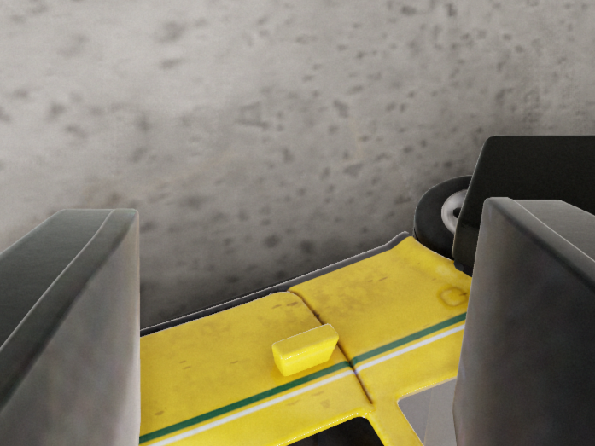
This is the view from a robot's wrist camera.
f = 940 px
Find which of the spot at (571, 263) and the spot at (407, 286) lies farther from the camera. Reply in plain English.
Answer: The spot at (407, 286) is the more distant one.
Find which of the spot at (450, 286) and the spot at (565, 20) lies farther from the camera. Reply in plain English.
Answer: The spot at (565, 20) is the more distant one.
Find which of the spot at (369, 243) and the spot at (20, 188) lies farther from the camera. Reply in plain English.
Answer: The spot at (369, 243) is the more distant one.
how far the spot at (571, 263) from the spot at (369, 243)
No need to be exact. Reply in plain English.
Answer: It comes to 9 cm.
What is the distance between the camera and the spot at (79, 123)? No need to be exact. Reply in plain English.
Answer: The depth is 11 cm.
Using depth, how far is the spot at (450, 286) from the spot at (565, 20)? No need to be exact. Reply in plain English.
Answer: It comes to 6 cm.
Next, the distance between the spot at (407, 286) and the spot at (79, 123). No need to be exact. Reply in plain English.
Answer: About 4 cm.
